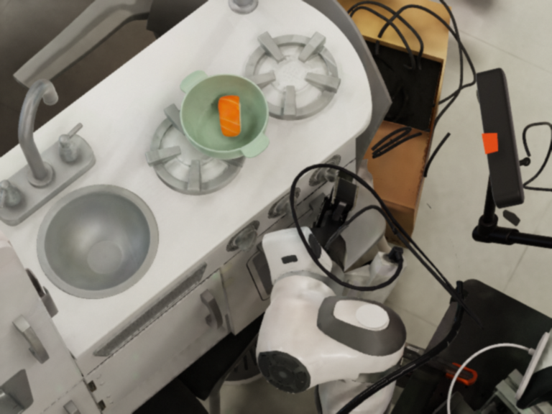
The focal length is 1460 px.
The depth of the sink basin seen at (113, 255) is seven feet.
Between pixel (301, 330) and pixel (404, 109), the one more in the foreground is pixel (301, 330).
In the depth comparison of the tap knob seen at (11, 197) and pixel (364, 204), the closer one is the tap knob seen at (11, 197).
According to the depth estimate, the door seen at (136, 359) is seven feet from the camera.
